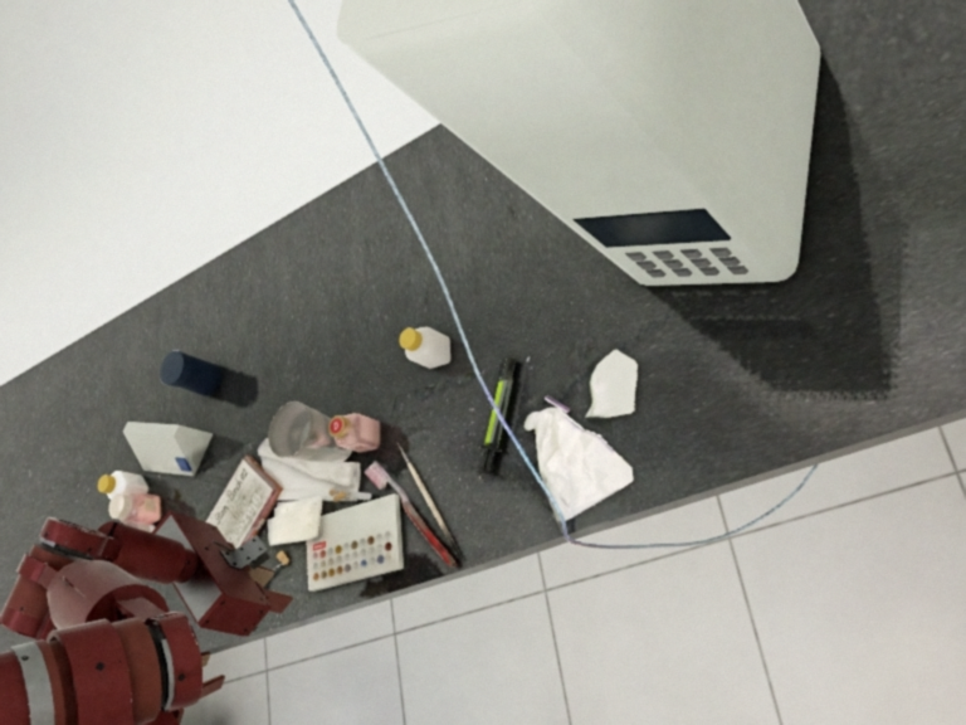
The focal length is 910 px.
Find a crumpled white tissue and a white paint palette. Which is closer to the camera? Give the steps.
Crumpled white tissue: pixel (584, 481), depth ≈ 100.1 cm
White paint palette: pixel (366, 530), depth ≈ 114.6 cm
Depths: 100.1 < 114.6
Closer to the camera: crumpled white tissue
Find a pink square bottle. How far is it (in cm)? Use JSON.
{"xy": [365, 428], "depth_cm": 116.3}
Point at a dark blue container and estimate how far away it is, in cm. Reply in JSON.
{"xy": [205, 385], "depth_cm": 138.0}
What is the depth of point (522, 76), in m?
0.635
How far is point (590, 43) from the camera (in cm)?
58.9
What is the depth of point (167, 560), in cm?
92.5
